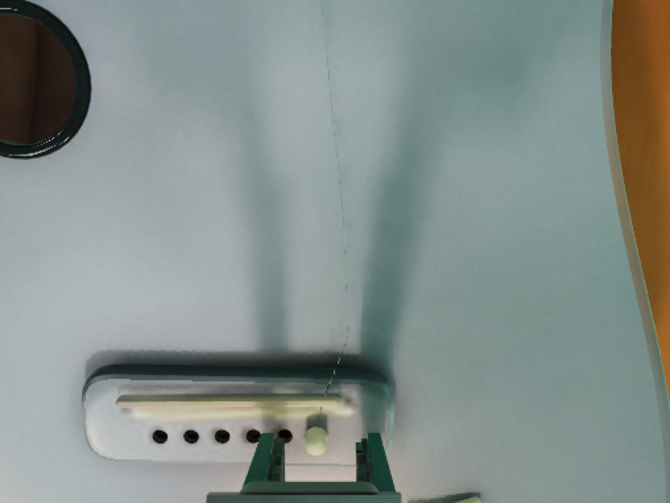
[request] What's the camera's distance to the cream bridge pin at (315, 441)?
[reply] around 0.175 m
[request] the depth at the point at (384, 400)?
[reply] around 0.180 m
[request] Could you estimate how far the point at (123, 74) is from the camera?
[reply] around 0.164 m
